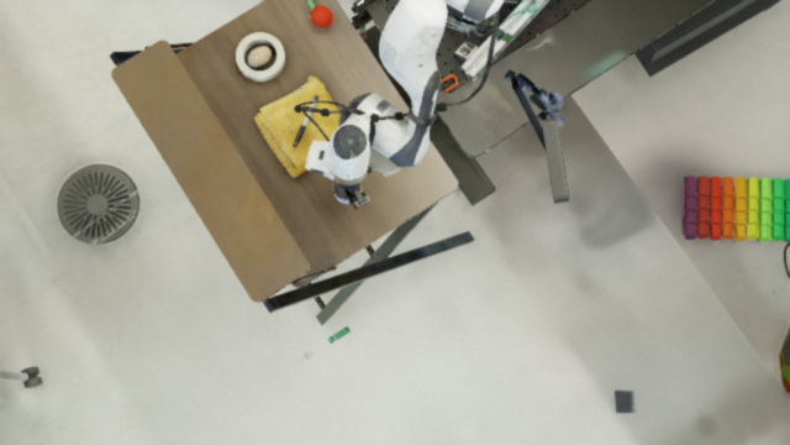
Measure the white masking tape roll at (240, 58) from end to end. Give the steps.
Physical span ≈ 11.9 cm
Opposite edges: (260, 32), (260, 81)
Span in the image = 81 - 32 = 49 px
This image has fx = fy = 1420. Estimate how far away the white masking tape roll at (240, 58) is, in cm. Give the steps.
Depth = focal length × physical span / span in the image = 1420 × 11.9 / 49 = 344.9 cm
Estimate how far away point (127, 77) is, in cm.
320.5
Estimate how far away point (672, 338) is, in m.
3.913
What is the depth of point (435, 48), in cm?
274.2
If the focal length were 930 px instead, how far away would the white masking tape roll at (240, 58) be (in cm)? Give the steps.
Depth = focal length × physical span / span in the image = 930 × 11.9 / 49 = 225.9 cm
